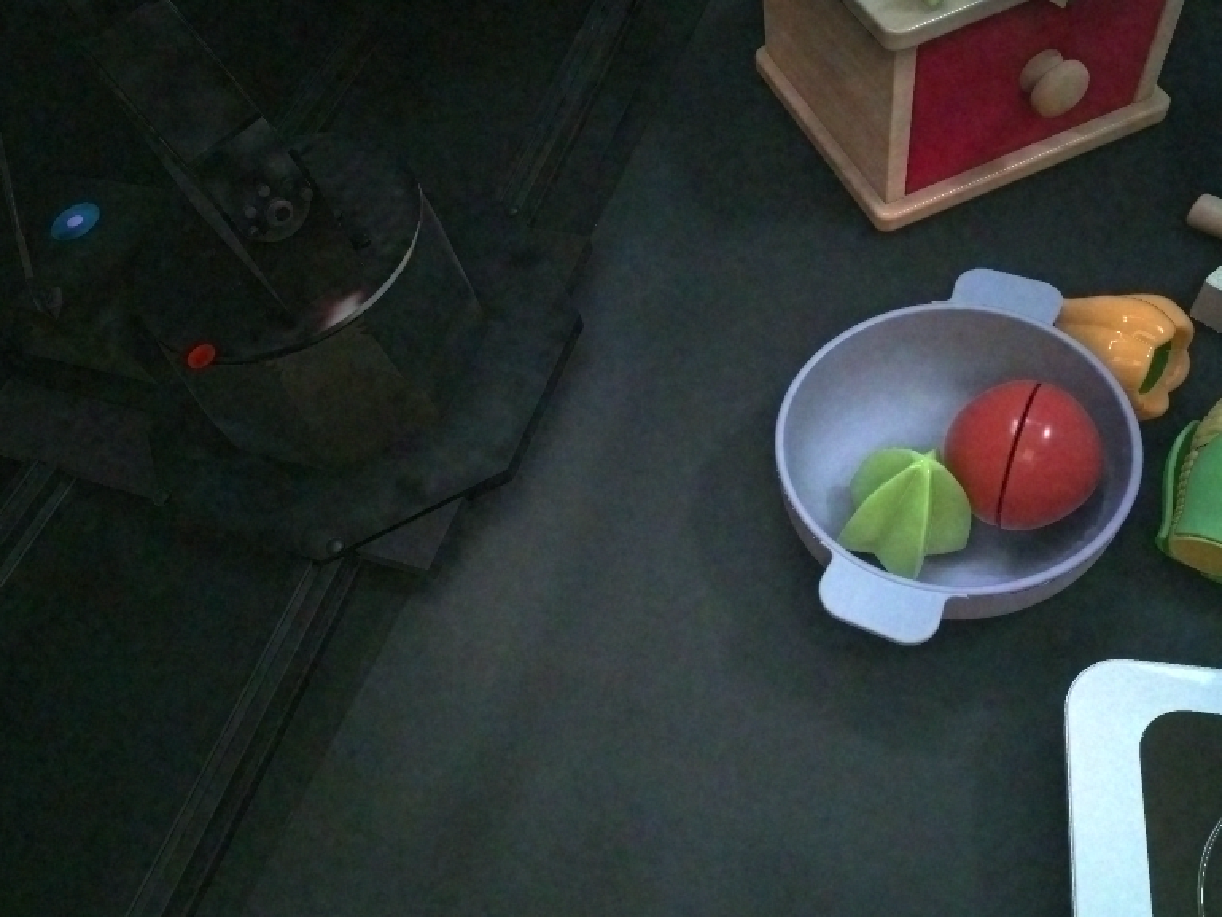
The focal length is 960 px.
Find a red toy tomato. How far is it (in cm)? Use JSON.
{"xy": [1036, 489], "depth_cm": 32.1}
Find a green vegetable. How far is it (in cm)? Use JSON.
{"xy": [907, 505], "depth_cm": 33.5}
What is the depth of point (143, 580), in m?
0.433
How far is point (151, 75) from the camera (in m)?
0.289
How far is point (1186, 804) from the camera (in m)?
0.275
